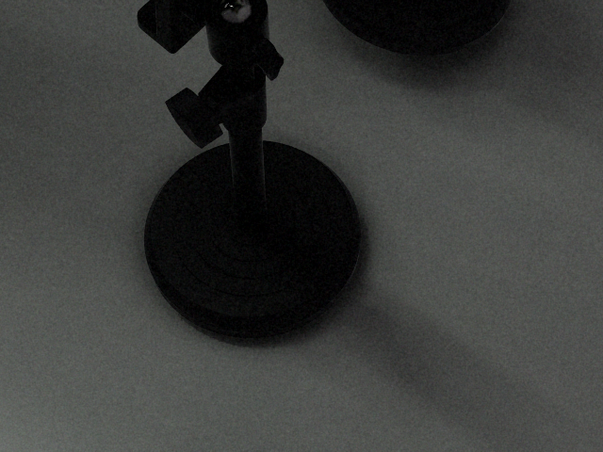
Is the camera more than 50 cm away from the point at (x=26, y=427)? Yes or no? yes
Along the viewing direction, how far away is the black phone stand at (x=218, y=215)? 81.1 cm
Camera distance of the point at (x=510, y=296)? 80.9 cm
